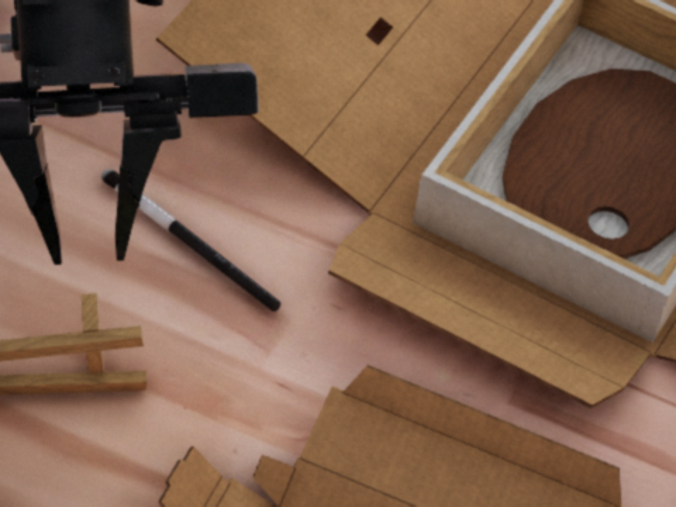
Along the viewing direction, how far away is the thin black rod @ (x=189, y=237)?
1.37 m
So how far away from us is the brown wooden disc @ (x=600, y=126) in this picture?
1.46 m
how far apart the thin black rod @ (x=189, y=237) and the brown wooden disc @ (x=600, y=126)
0.26 m
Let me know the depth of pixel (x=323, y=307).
1.36 m
